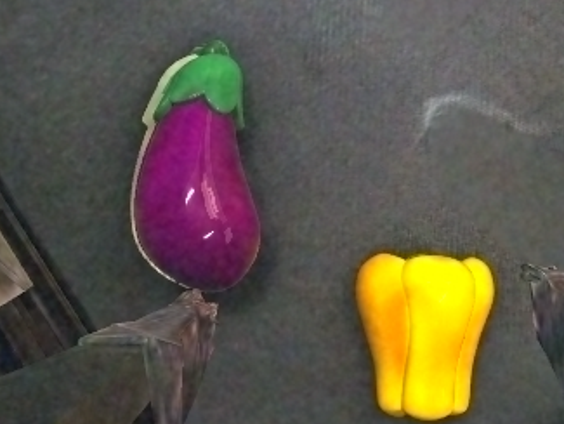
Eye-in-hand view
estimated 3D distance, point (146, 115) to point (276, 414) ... 11 centimeters.
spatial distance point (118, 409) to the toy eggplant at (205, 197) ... 13 centimeters.
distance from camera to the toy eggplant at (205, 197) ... 24 centimeters.
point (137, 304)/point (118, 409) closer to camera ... Point (118, 409).
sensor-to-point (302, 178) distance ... 28 centimeters.
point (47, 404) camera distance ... 10 centimeters.
